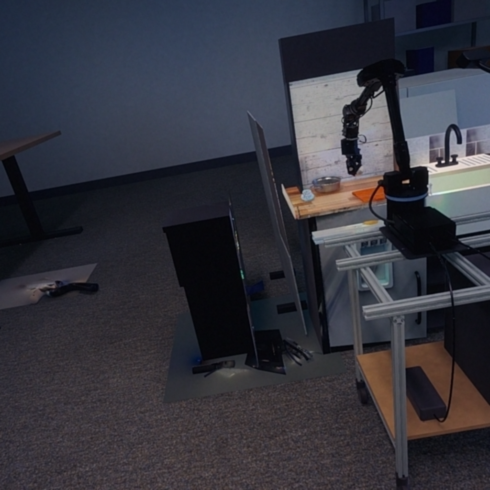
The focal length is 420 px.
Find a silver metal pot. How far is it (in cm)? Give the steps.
Pixel: (326, 185)
Opposite edges: (313, 184), (340, 184)
Span in pixels = 340 - 313 = 27 px
Real span ≈ 8.5 cm
Depth = focal length · real span / span in pixels = 420 · 8.5 / 27 = 132.2 cm
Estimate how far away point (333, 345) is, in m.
1.438
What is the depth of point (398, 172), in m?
0.982
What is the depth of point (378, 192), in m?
1.276
